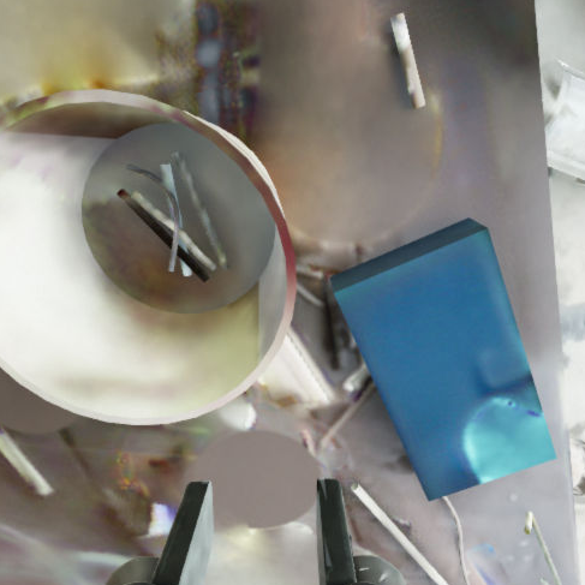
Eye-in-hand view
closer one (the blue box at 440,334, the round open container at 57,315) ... the round open container
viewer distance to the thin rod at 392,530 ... 28 cm
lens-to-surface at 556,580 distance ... 28 cm
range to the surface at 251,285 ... 22 cm
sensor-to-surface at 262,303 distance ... 19 cm
